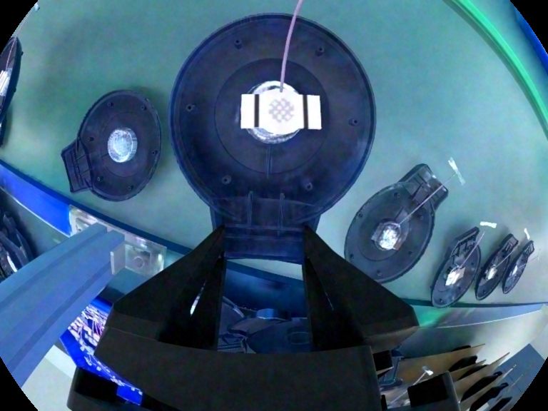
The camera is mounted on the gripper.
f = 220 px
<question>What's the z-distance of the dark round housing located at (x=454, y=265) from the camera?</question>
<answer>About 220mm from the camera.</answer>
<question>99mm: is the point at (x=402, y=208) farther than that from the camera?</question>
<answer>Yes.</answer>
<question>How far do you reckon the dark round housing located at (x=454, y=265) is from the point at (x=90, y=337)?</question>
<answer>Just about 599mm.</answer>
